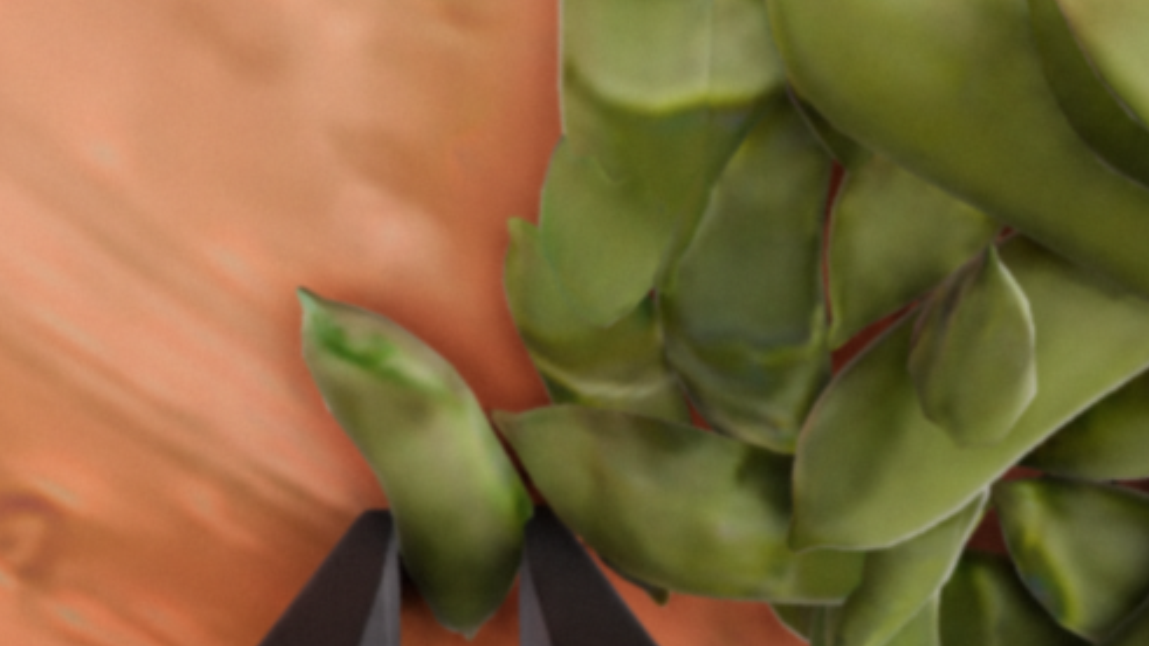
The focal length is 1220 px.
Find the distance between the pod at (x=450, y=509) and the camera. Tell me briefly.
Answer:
Around 104 mm.
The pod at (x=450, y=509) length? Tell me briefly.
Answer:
Somewhere around 30 mm.
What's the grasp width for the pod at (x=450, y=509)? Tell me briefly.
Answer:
About 11 mm across.
